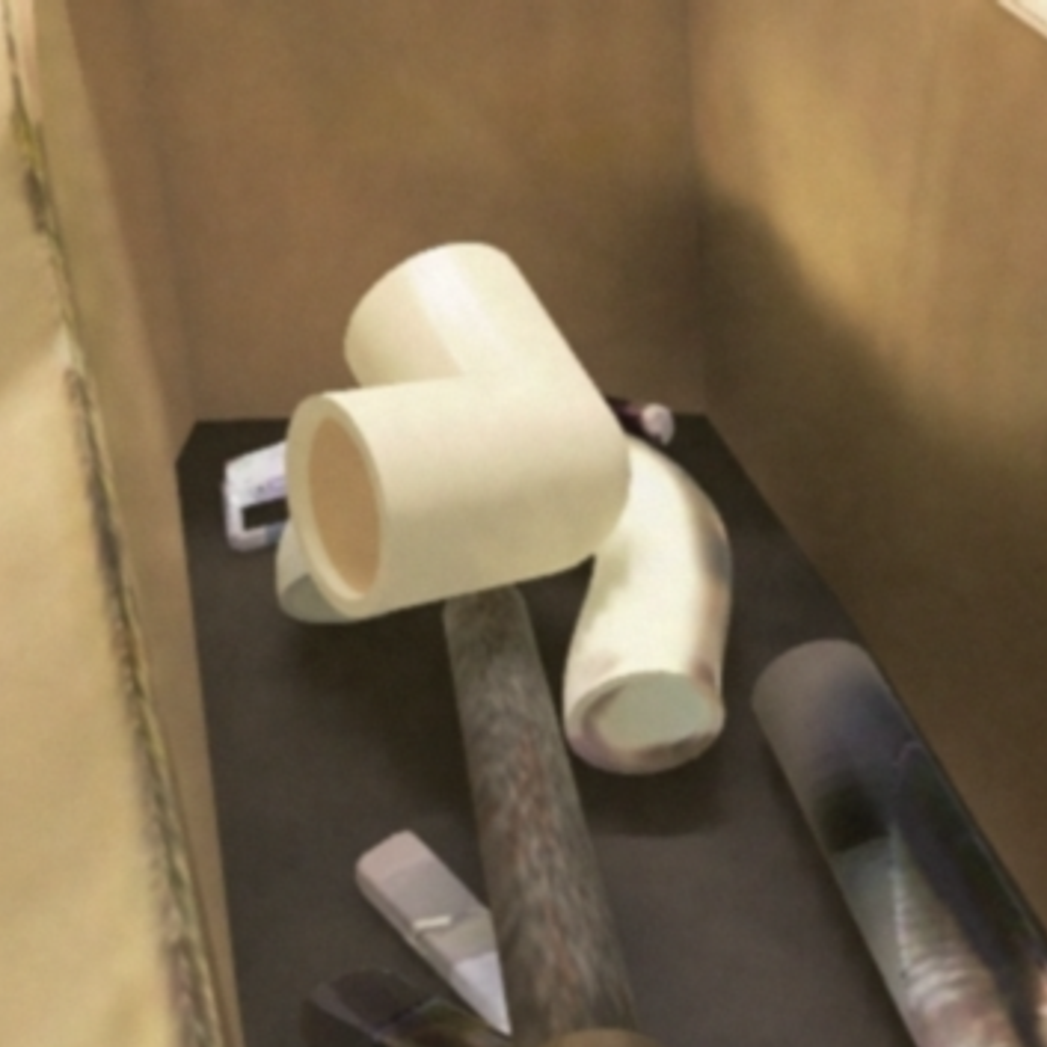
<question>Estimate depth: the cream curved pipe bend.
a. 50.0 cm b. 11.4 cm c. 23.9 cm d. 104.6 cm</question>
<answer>c</answer>
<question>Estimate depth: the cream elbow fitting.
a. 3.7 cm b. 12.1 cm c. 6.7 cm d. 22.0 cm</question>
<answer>d</answer>
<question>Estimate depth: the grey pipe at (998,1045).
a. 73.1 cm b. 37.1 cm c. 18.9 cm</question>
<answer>c</answer>
